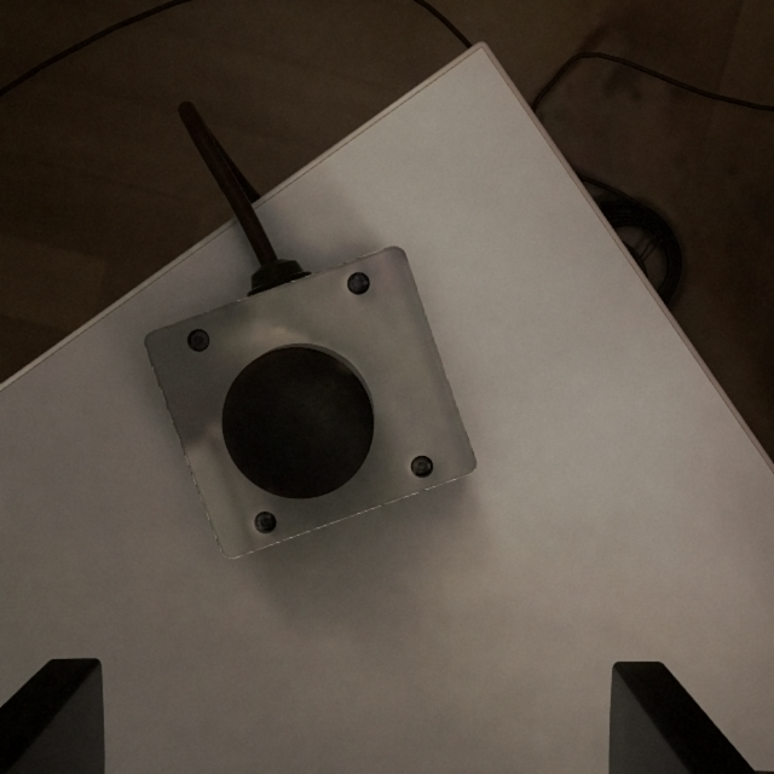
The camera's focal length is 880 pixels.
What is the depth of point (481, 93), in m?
0.308
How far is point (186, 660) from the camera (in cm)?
31.5
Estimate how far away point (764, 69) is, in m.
1.030
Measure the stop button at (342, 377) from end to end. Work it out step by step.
Physical span ≈ 8.0 cm
Endpoints: (177, 437), (435, 344)
Apparent span = √((435 - 177)² + (437 - 344)²) = 274 px
